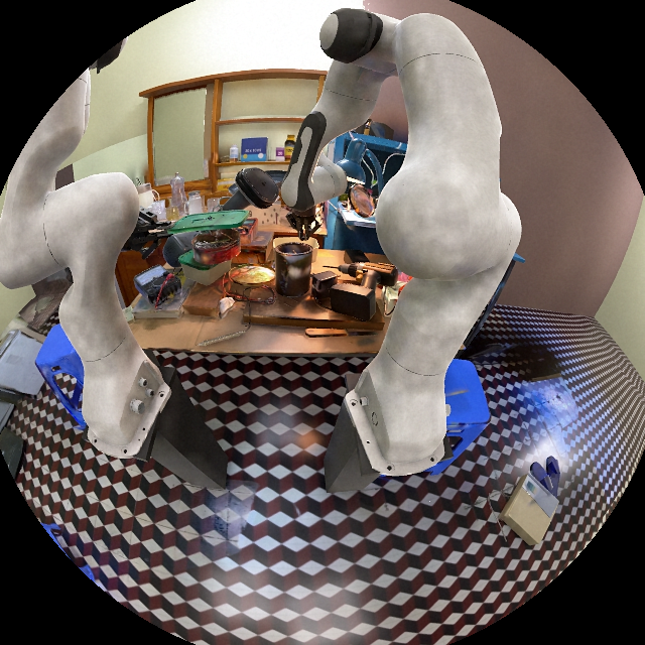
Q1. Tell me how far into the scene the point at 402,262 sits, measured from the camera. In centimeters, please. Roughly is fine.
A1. 18

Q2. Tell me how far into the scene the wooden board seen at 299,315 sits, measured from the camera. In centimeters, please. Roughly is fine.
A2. 57

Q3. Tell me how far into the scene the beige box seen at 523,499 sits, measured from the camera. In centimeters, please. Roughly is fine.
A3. 58

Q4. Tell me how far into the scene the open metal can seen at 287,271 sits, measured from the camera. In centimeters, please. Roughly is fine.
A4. 58

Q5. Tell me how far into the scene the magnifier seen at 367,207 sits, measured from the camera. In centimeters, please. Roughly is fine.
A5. 59

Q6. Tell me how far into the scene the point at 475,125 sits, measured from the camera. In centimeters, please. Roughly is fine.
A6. 13

